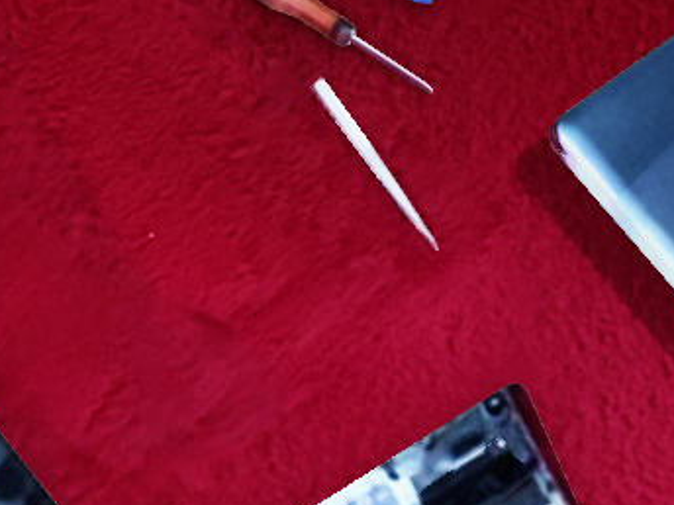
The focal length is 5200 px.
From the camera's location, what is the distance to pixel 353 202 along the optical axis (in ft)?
10.06

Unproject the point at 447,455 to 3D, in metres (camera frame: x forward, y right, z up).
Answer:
(2.969, 0.063, -0.116)

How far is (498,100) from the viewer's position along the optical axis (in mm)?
3079

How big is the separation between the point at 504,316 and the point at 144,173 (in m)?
0.23

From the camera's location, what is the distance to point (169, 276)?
3.06 m

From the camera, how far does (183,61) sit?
311.1 cm

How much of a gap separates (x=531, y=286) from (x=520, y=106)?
11.4 centimetres

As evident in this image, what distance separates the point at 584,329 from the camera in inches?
118.96

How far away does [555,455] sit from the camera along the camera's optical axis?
2963mm

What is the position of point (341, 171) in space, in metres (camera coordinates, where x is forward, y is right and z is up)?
(3.074, 0.003, 0.048)

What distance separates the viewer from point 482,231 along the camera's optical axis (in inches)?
120.09

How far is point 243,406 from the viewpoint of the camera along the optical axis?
9.935 ft

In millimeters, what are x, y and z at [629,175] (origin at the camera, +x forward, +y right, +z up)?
(2939, 166, 44)

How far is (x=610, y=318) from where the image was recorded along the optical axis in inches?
118.99
